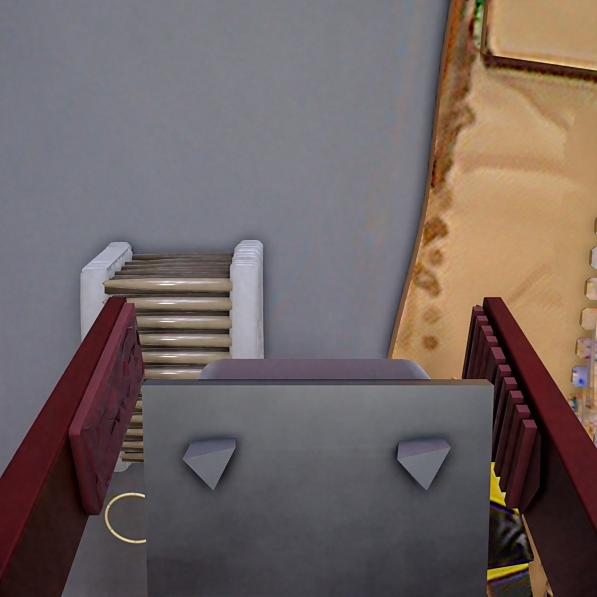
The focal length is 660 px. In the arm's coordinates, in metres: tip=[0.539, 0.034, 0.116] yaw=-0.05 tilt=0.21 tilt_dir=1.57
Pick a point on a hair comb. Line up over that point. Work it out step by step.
Hair comb: pixel (588, 318)
Going straight down, the gripper lands at: (304, 258)
Offset right in the image ≈ 0.094 m
Offset up in the image ≈ -0.017 m
Image right, in the arm's axes = (cos(yaw), sin(yaw)) = (cos(-0.05), sin(-0.05)) = (0.999, -0.050)
Image up, in the arm's axes = (-sin(yaw), cos(yaw)) = (0.050, 0.999)
Move = offset right × image right + offset up × image up = 0.094 × (0.999, -0.050) + (-0.017) × (0.050, 0.999) = (0.093, -0.022) m
Target = tip + move = (0.539, 0.034) + (0.093, -0.022) = (0.632, 0.012) m
Distance to move = √(0.093² + (-0.022)²) = 0.096 m
Lined up already (within 0.02 m)? 0.096 ≥ 0.02, so no
